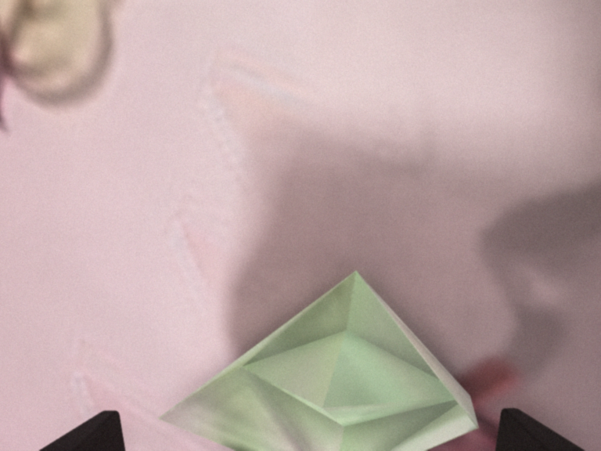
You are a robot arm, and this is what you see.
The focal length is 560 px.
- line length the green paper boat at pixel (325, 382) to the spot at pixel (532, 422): 41 mm
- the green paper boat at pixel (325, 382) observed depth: 116 mm
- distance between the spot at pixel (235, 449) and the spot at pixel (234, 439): 2 mm
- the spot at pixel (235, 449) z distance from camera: 120 mm
